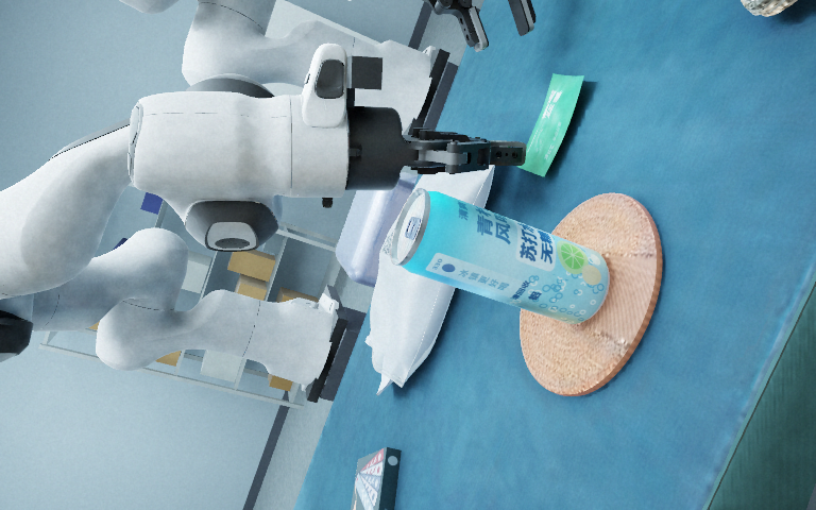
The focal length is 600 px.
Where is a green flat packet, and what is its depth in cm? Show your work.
Position in the image: (553, 118)
Opposite edges: (532, 172), (570, 75)
Size in the image = √((570 − 532)² + (172 − 75)²) = 104 px
Actual size ≈ 9.7 cm
Depth = focal length × actual size / size in the image = 600 × 9.7 / 104 = 56.0 cm
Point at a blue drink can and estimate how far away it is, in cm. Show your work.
Position in the image: (522, 264)
Opposite edges: (397, 222), (604, 299)
Size in the image = √((604 − 397)² + (299 − 222)²) = 221 px
Actual size ≈ 15.1 cm
Depth = focal length × actual size / size in the image = 600 × 15.1 / 221 = 41.0 cm
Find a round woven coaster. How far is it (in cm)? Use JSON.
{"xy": [625, 251], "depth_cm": 41.5}
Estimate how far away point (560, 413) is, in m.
0.44
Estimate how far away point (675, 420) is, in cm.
34.1
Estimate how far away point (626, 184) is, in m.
0.45
